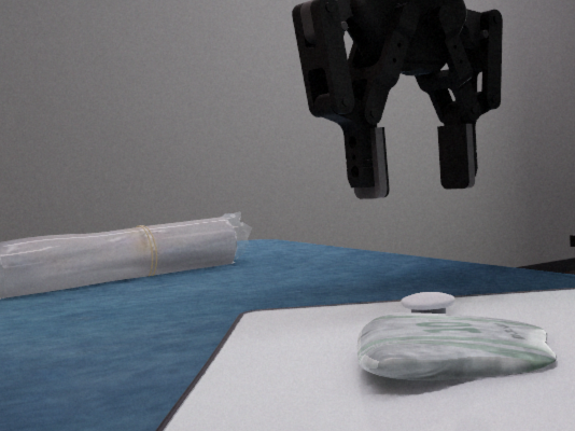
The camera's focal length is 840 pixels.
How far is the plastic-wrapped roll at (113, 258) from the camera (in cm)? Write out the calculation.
True size: about 4.1 cm
Endpoints: (110, 231), (116, 280)
Apparent size = sqrt((116 - 110)^2 + (280 - 231)^2) = 49 px
Distance from the camera = focal length * true size / apparent size = 840 * 4.1 / 49 = 70.3 cm
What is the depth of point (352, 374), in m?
0.35
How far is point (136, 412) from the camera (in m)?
0.33
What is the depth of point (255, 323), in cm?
46.9
